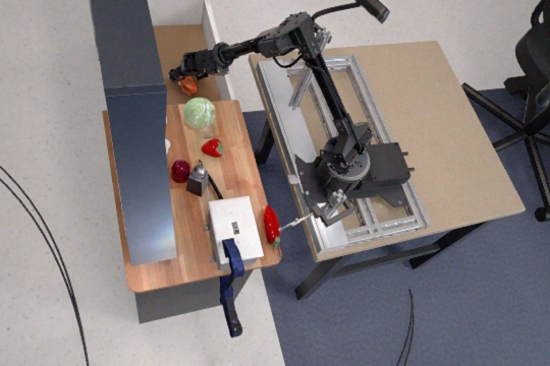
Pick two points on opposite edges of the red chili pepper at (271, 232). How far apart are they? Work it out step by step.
True span ≈ 7.5 cm
Endpoints: (271, 209), (271, 245)
Span in pixels = 245 - 209 = 36 px
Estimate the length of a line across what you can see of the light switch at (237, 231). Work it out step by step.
True span ≈ 8.5 cm
Endpoints: (211, 236), (256, 228)
Span in pixels = √((256 - 211)² + (236 - 228)²) = 46 px
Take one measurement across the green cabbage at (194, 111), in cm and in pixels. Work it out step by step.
True span ≈ 6.0 cm
Endpoints: (194, 98), (194, 127)
Span in pixels = 127 - 98 = 29 px
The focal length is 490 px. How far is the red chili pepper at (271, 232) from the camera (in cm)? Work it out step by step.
Distance = focal length · true span / span in pixels = 490 · 7.5 / 36 = 102.1 cm
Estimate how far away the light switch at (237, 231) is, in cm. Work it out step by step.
Distance = focal length · true span / span in pixels = 490 · 8.5 / 46 = 90.5 cm
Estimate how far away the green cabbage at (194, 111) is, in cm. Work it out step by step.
Distance = focal length · true span / span in pixels = 490 · 6.0 / 29 = 101.4 cm
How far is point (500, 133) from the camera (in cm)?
201.6
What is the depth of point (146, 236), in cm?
77.1
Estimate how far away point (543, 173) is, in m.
1.822
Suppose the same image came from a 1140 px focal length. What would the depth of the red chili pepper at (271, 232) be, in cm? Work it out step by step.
Distance = focal length · true span / span in pixels = 1140 · 7.5 / 36 = 237.5 cm
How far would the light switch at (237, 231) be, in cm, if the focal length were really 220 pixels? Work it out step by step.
Distance = focal length · true span / span in pixels = 220 · 8.5 / 46 = 40.7 cm
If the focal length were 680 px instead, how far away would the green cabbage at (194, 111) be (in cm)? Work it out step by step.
Distance = focal length · true span / span in pixels = 680 · 6.0 / 29 = 140.7 cm
